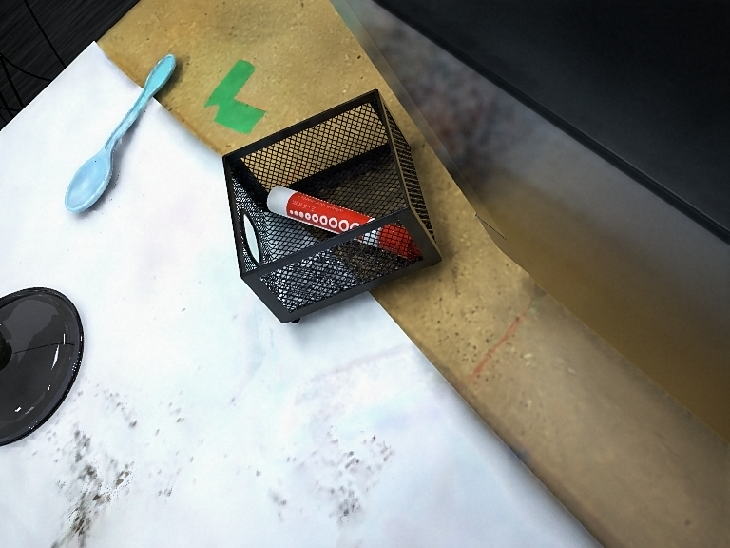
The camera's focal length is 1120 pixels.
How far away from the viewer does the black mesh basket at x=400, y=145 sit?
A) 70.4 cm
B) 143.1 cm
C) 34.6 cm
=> A
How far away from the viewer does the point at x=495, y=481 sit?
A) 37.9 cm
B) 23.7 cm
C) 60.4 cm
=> C
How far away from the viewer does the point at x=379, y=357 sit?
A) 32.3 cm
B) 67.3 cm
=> B
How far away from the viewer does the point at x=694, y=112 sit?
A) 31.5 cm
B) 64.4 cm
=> A
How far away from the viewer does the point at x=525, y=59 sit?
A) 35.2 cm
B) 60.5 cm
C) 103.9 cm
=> A
